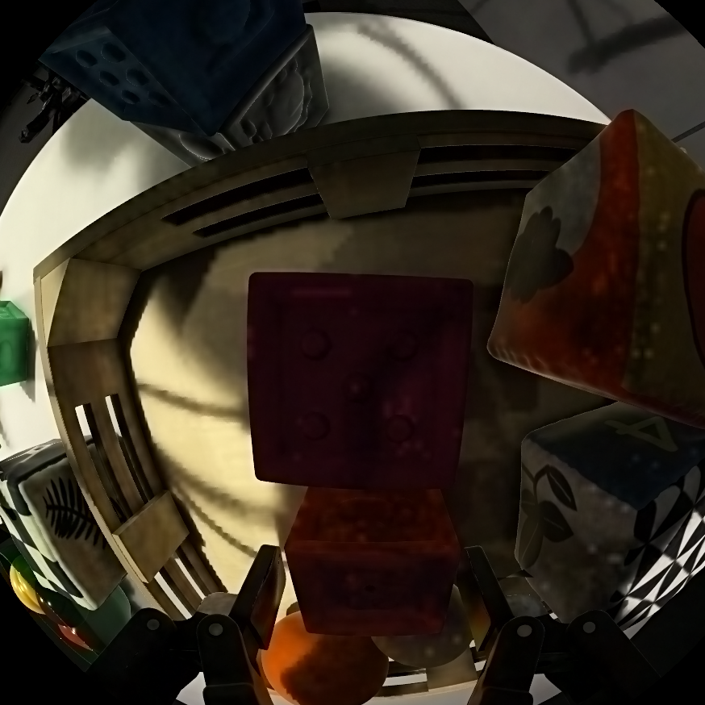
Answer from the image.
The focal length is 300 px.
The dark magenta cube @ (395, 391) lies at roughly 7.3 cm from the camera.
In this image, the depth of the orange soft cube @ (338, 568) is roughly 8.2 cm.
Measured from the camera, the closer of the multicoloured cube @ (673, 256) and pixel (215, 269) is the multicoloured cube @ (673, 256).
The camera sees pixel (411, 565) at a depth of 7.9 cm.
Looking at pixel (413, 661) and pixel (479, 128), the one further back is pixel (413, 661).
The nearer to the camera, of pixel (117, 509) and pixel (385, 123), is pixel (385, 123).
